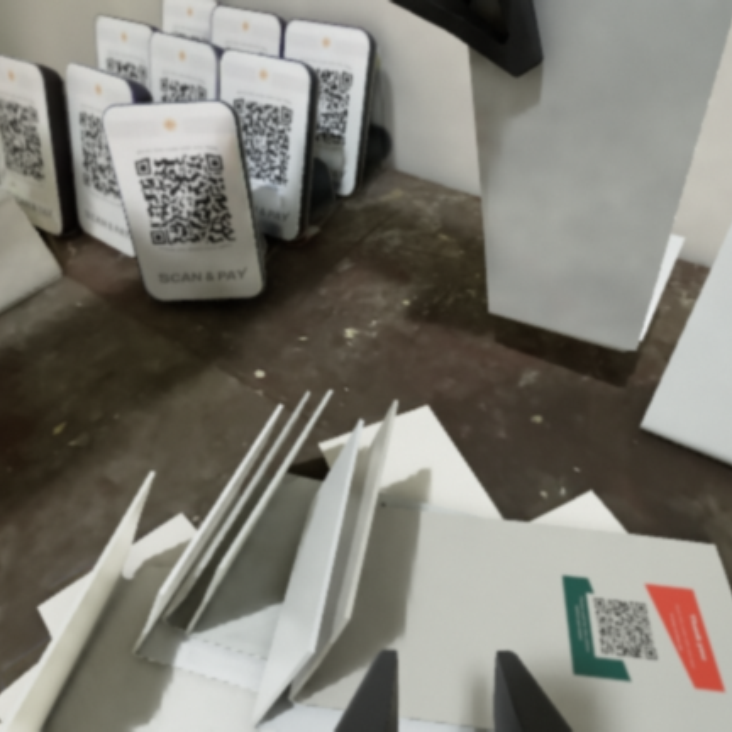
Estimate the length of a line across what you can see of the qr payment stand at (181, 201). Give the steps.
Real size ≈ 10.3 cm
Endpoints: (125, 213), (250, 187)
Apparent size = sqrt((250 - 125)^2 + (213 - 187)^2) = 128 px
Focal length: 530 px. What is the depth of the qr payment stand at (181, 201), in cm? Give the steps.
Distance = focal length * real size / apparent size = 530 * 10.3 / 128 = 42.6 cm
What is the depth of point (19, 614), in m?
0.29
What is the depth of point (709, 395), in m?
0.32
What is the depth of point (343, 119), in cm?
52.1
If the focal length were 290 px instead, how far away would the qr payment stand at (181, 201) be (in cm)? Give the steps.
Distance = focal length * real size / apparent size = 290 * 10.3 / 128 = 23.3 cm
